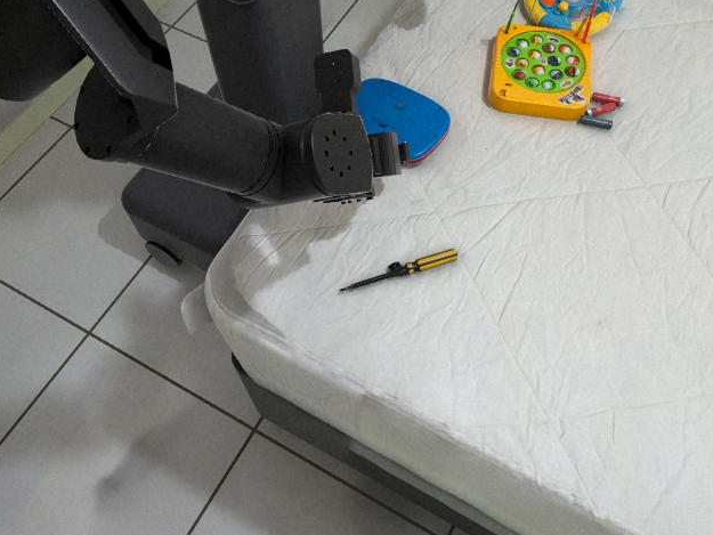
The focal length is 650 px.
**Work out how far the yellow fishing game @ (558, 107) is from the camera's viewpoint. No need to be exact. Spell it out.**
One hundred three centimetres.

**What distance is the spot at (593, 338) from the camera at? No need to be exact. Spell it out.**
Eighty-seven centimetres.

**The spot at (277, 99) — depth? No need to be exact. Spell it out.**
One hundred twelve centimetres.

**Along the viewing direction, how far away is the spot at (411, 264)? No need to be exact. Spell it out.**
Ninety-one centimetres.

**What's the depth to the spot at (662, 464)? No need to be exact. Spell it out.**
Seventy-nine centimetres.

